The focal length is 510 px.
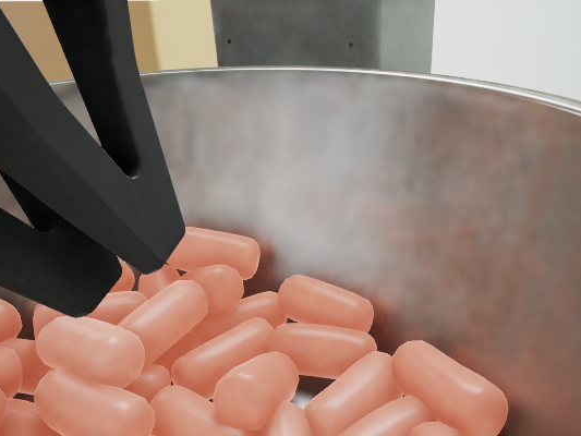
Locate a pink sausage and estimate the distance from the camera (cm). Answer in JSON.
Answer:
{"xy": [483, 404], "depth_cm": 13.7}

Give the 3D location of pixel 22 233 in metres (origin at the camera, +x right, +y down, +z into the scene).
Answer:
(-0.043, 0.003, 0.084)

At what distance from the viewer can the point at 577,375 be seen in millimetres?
122

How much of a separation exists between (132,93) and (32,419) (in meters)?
0.12

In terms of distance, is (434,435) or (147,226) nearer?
(147,226)

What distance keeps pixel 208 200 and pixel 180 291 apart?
0.188 feet

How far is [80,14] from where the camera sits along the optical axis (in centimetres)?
8.7

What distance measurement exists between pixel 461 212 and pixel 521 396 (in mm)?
63

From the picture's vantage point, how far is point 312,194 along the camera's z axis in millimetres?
220

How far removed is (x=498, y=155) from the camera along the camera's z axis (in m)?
0.16

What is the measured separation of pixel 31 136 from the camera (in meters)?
0.07

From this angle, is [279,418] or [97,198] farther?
[279,418]

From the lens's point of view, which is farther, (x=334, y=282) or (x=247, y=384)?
(x=334, y=282)

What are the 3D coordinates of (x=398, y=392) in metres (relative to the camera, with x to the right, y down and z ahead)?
(0.035, 0.057, 0.164)

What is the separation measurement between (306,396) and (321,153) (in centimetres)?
9.8

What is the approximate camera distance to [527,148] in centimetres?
15.1

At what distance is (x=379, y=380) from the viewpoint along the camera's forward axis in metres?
0.16

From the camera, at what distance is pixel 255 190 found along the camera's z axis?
228mm
